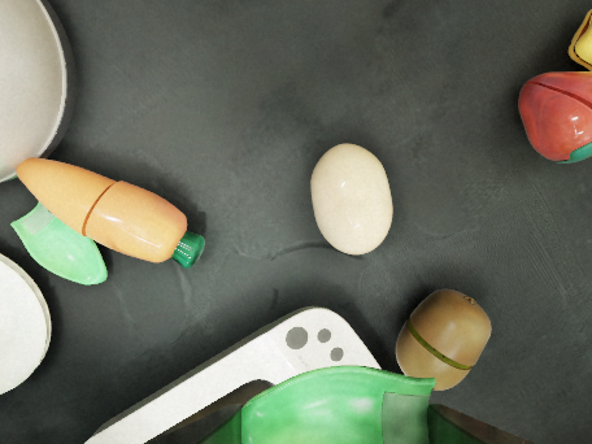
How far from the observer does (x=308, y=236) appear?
26.2cm

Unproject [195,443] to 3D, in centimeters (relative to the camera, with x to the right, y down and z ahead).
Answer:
(-2.1, 4.7, 9.2)

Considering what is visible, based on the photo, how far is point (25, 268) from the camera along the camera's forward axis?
0.266 meters

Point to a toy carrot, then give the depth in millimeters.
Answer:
(161,238), 226 millimeters

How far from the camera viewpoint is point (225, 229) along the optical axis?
260mm

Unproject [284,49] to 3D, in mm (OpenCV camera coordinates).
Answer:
(-6, -96, 236)

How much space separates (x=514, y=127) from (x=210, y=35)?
184mm

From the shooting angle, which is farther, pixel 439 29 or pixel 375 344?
pixel 375 344

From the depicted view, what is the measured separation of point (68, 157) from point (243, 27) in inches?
4.87

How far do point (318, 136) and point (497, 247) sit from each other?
135mm

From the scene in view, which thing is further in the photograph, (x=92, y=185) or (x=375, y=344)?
(x=375, y=344)

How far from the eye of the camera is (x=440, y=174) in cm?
25.3

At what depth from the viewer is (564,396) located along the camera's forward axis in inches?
11.48

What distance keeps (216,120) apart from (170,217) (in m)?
0.061

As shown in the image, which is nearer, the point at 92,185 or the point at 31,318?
the point at 92,185

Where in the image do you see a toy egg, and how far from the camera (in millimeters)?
[347,175], 212 millimeters

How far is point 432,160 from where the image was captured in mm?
251

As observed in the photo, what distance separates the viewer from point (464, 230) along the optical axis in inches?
10.29

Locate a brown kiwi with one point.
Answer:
(455,331)

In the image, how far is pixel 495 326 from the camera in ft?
0.912
